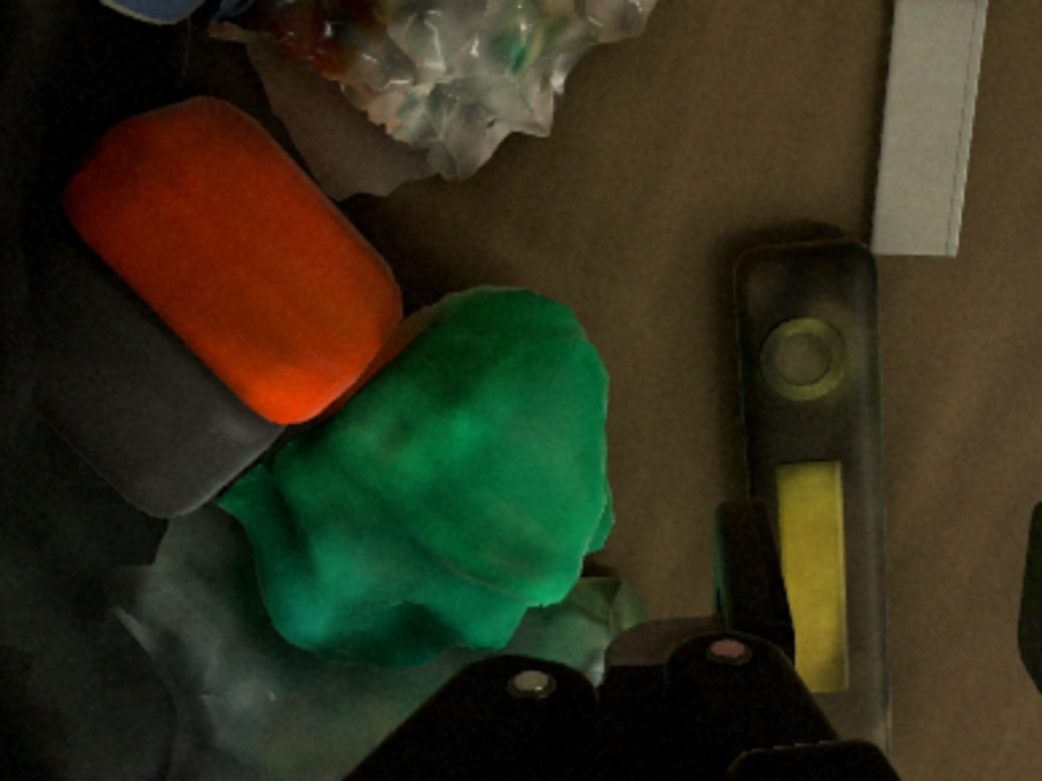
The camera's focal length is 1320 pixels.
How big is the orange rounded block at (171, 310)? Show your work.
Actual size ≈ 5.7 cm
Endpoints: (48, 423), (311, 182)
Apparent size = √((311 − 48)² + (423 − 182)²) = 357 px
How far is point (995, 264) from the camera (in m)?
0.238
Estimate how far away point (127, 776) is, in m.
0.190
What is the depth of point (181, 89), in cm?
23.1
